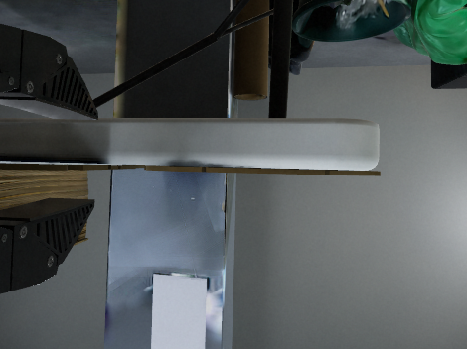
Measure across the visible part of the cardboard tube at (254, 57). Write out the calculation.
True size: about 9.3 cm
Opposite edges: (234, 57), (268, 58)
Size in pixels = sqrt((268 - 234)^2 + (58 - 57)^2) = 34 px
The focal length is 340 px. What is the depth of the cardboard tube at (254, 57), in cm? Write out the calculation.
Depth = focal length * true size / size in pixels = 340 * 9.3 / 34 = 93.0 cm
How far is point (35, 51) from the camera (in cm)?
13.6
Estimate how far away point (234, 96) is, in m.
0.984
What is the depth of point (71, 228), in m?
0.172
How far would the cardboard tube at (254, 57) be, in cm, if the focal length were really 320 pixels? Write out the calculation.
Depth = focal length * true size / size in pixels = 320 * 9.3 / 34 = 87.5 cm
